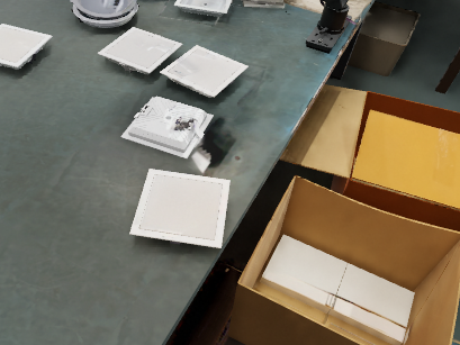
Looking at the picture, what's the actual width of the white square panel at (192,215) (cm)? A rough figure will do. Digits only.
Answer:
12
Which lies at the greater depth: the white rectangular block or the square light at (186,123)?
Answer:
white rectangular block
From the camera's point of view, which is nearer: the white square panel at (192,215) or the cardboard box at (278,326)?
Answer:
white square panel
